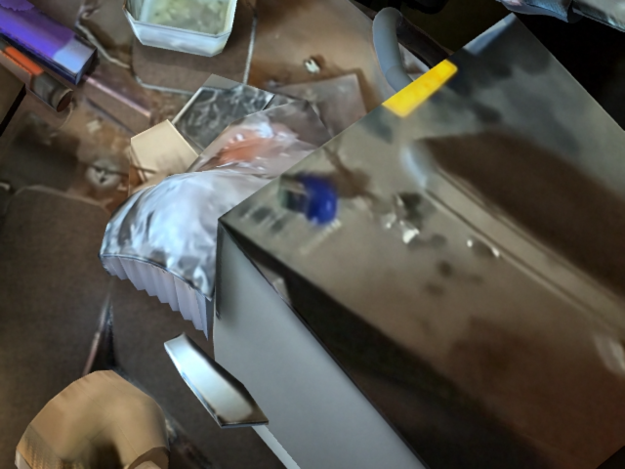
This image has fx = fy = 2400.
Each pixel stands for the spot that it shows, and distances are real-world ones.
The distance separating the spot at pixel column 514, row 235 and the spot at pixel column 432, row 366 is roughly 78 mm.
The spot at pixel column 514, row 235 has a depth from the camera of 1090 mm.
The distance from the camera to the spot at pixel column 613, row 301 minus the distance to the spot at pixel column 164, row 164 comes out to -180 mm.
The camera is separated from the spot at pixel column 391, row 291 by 1070 mm.
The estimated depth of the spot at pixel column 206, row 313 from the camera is 1180 mm.
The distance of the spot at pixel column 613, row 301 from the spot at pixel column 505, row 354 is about 58 mm.
